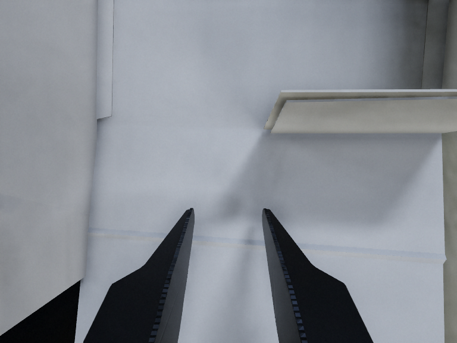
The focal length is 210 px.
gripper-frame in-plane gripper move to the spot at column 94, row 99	6.3 cm left, then 3.3 cm up
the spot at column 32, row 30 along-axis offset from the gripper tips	2.3 cm
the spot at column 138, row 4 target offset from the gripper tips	4.2 cm left, then 7.2 cm up, then 6.4 cm forward
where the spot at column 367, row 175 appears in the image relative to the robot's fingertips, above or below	above
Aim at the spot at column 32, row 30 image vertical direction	up
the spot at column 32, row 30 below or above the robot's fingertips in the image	above
